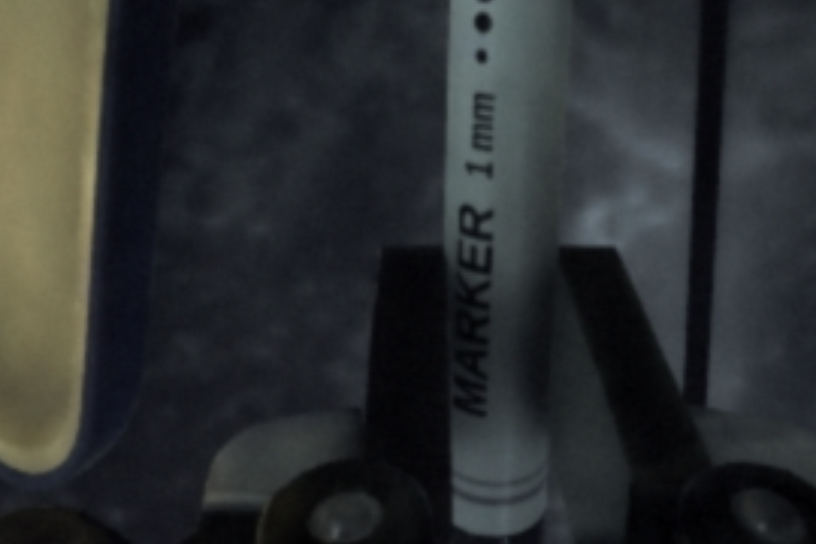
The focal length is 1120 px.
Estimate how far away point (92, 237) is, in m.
0.136
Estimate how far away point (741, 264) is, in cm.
19.7
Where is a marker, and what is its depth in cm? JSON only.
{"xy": [509, 412], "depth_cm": 11.6}
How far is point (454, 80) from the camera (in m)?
0.106
